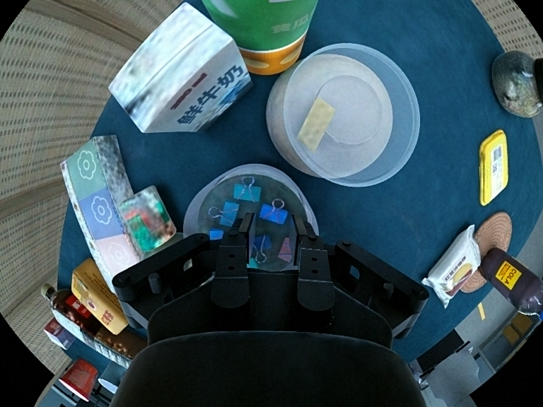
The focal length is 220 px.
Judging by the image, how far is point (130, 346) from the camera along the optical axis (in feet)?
0.833

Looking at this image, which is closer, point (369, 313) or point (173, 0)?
point (369, 313)

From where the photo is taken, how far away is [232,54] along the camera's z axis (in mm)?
92

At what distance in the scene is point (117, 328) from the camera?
23.0cm

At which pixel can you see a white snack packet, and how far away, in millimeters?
(462, 252), 205 millimeters

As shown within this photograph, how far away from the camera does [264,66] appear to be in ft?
0.490

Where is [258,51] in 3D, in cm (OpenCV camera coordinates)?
(-0.9, -9.9, 11.8)

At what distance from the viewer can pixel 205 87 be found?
107mm

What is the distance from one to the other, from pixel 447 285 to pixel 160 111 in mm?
362

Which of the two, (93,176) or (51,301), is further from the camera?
(51,301)

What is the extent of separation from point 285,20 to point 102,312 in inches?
15.00

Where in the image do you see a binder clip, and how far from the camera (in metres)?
[266,212], 0.160 metres

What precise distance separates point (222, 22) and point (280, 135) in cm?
9.7

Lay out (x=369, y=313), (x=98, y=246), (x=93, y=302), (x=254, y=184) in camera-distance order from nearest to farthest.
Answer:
(x=369, y=313) → (x=254, y=184) → (x=98, y=246) → (x=93, y=302)

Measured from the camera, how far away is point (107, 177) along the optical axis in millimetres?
171

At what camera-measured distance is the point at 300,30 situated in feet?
0.334

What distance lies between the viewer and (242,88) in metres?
0.162

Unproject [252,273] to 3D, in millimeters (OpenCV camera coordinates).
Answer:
(-8, 29, 86)

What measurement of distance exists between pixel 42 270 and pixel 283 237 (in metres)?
0.925
